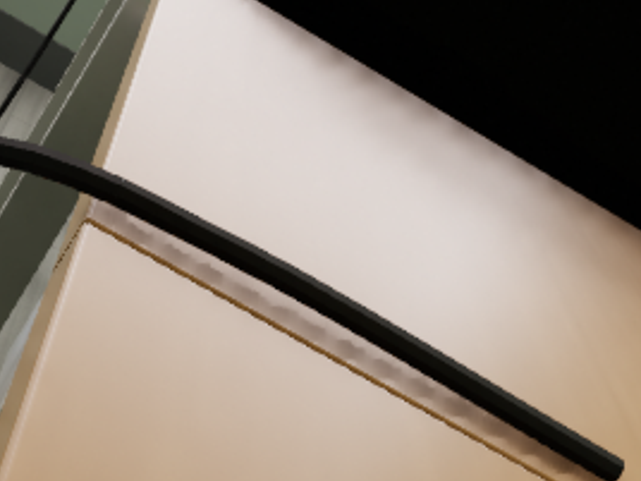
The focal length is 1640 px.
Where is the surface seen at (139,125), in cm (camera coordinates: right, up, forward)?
(-4.9, 3.1, 44.4)

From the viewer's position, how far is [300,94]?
0.599 m

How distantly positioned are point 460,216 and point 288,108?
0.232 ft

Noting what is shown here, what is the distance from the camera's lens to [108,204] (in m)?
0.373

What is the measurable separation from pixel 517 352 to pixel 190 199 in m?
0.109

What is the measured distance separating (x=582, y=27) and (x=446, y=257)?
0.825 ft

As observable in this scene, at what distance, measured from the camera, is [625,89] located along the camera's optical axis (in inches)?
29.07

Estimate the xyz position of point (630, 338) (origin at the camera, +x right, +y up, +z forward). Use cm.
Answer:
(10.5, -3.3, 55.7)

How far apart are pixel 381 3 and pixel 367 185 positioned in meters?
0.204

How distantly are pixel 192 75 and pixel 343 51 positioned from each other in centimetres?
20.5

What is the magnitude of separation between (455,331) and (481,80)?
12.09 inches

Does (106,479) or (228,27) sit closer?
(106,479)

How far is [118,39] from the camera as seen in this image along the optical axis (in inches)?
52.25

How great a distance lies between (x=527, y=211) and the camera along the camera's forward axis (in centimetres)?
65.1

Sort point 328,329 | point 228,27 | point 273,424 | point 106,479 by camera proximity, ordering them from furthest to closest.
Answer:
point 228,27, point 328,329, point 273,424, point 106,479

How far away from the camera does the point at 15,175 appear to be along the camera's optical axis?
2.346 metres

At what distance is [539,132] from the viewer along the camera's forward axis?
2.437 ft

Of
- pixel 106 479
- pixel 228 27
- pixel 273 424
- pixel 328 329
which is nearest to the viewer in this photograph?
pixel 106 479

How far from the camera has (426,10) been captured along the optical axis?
721 mm

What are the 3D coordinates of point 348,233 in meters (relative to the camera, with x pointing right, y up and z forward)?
(0.008, 0.002, 0.469)

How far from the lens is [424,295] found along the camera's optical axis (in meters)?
0.457

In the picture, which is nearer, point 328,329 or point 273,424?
point 273,424
